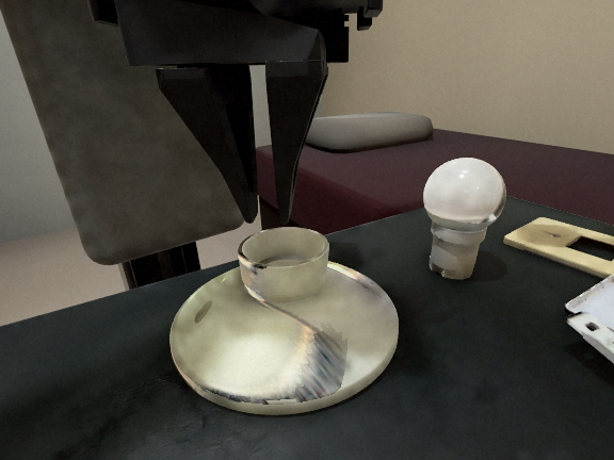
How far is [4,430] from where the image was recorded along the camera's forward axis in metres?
0.164

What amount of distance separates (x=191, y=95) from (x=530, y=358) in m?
0.223

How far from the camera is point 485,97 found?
1.772 metres

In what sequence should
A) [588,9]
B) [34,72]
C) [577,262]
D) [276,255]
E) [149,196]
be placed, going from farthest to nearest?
[588,9]
[149,196]
[577,262]
[34,72]
[276,255]

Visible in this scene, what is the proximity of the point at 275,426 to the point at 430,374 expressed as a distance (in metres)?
0.088

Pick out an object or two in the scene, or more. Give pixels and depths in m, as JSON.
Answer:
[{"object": "white ceiling lamp holder", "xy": [276, 330], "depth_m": 0.179}, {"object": "beige lamp socket", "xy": [463, 247], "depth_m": 0.254}, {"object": "light bulb", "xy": [459, 193], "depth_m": 0.234}]

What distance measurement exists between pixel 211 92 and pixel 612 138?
185.3 centimetres

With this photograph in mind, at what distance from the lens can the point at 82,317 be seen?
0.240 meters

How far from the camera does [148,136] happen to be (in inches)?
12.00

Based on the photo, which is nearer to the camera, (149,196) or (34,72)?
(34,72)

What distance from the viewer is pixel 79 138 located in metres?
0.275

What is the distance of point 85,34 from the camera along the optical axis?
0.843ft

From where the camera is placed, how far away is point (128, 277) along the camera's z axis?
0.465 m

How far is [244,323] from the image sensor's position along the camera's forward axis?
185mm

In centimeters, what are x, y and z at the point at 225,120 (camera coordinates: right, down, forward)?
(-3.3, -4.5, 13.8)

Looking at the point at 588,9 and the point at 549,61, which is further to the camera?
the point at 549,61

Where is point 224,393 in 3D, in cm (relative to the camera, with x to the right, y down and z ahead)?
(-4.1, 8.1, 16.6)

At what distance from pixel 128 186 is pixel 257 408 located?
0.776 feet
